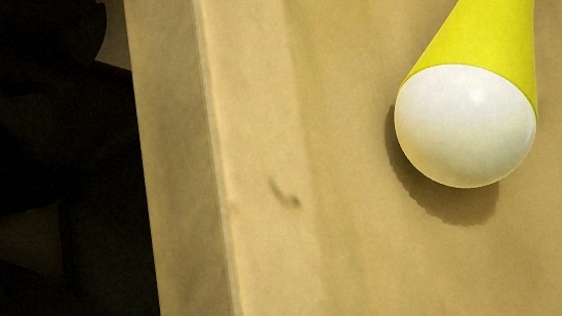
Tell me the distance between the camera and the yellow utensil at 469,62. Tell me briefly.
42.1 centimetres, roughly.
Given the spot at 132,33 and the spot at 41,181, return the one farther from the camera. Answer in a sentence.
I think the spot at 41,181.
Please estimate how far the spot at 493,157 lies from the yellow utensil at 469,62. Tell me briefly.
About 1.9 centimetres apart.
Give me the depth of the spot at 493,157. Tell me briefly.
42.1 centimetres from the camera.
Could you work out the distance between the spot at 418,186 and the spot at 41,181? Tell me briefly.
Just about 20.6 centimetres.
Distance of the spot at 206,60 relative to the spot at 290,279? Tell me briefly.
About 4.4 centimetres, straight-line.
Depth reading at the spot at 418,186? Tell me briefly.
Around 43.7 centimetres.
